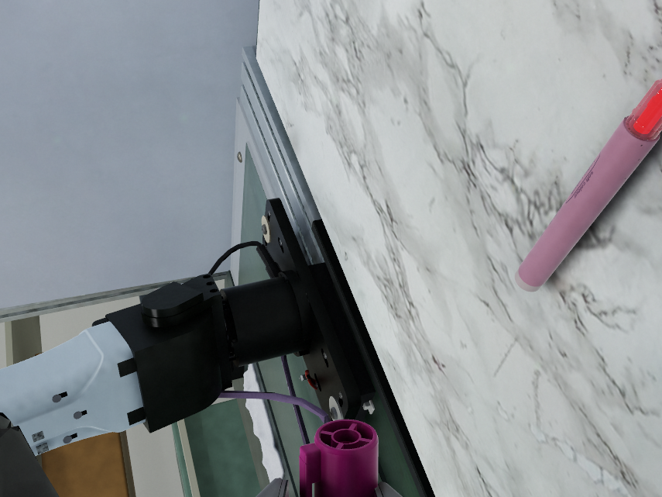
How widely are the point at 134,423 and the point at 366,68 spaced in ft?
0.915

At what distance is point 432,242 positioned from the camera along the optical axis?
1.025ft

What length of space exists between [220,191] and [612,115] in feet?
2.181

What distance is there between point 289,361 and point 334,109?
348mm

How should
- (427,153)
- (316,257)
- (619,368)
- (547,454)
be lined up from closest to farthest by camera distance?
1. (619,368)
2. (547,454)
3. (427,153)
4. (316,257)

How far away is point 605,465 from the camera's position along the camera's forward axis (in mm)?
219

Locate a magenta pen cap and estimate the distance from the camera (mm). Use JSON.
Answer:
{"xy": [332, 457], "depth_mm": 115}

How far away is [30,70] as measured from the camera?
23.31 inches

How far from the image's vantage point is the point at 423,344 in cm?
34.4

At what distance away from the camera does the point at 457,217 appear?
285 mm

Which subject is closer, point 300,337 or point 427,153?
point 427,153

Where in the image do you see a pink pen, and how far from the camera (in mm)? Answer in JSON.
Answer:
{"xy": [568, 219], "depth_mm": 196}

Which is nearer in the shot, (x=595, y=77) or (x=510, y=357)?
(x=595, y=77)

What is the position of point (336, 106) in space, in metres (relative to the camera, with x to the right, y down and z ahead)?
(0.004, -0.093, 0.406)

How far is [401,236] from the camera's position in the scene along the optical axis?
34.6cm

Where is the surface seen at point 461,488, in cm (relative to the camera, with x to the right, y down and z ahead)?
(7.0, 12.8, 33.2)

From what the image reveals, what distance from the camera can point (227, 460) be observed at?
1689mm

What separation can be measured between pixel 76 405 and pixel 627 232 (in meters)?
0.342

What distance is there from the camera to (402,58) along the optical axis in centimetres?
30.7
